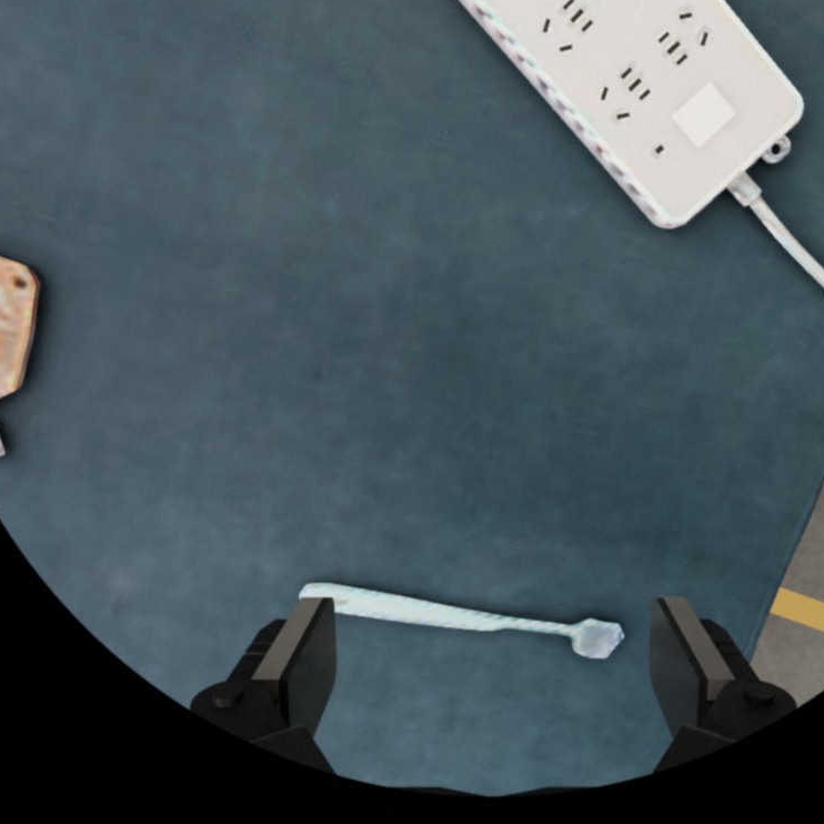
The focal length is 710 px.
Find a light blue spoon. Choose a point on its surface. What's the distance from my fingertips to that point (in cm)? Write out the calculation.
Where the fingertips would meet: at (493, 631), depth ≈ 16.8 cm
Light blue spoon: at (359, 601), depth ≈ 42.9 cm
Forward = object depth - fingertip depth = 42.9 - 16.8 = 26.1 cm
Right of the fingertips ≈ -8.0 cm
Down from the fingertips ≈ 6.8 cm
Distance = √(forward² + right² + down²) = √(26.1² + (-8.0)² + 6.8²) = 28.1 cm
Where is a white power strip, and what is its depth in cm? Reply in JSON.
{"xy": [672, 152], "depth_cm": 36.8}
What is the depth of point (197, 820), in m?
0.016
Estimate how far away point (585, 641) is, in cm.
43.4
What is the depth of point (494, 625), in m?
0.432
